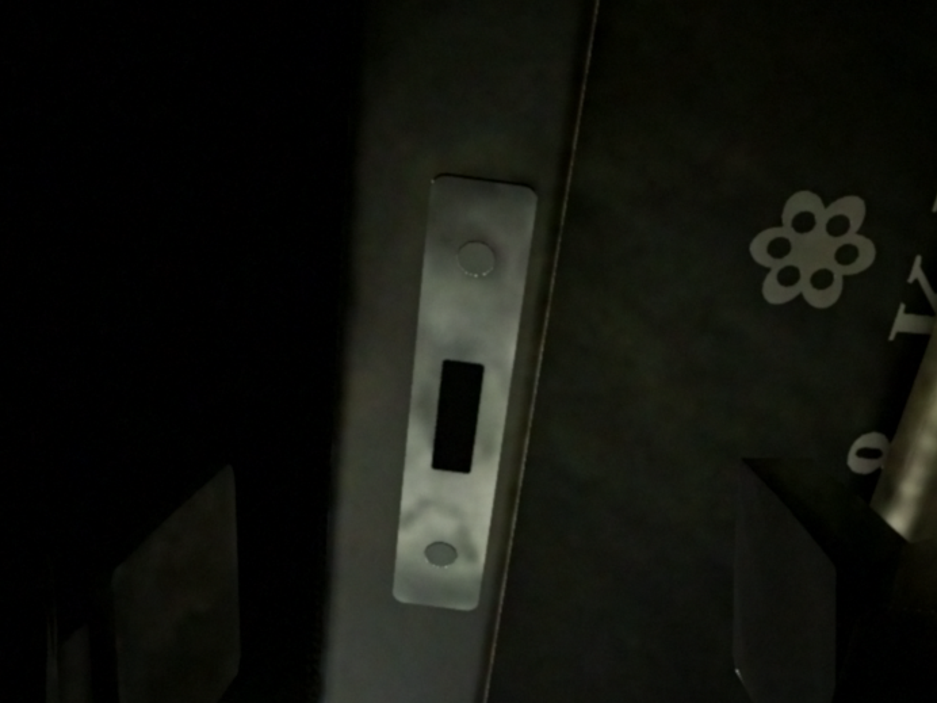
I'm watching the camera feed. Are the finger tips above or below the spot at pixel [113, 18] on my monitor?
below

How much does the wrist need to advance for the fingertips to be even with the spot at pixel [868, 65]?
~2.0 inches

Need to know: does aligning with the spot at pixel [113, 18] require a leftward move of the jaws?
yep

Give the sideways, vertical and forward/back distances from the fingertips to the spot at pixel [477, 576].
left 0.1 inches, down 0.4 inches, forward 0.8 inches

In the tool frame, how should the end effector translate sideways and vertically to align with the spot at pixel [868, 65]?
right 2.0 inches, up 2.1 inches

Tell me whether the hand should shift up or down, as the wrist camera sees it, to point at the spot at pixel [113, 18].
up

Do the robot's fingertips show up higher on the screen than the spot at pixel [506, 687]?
yep

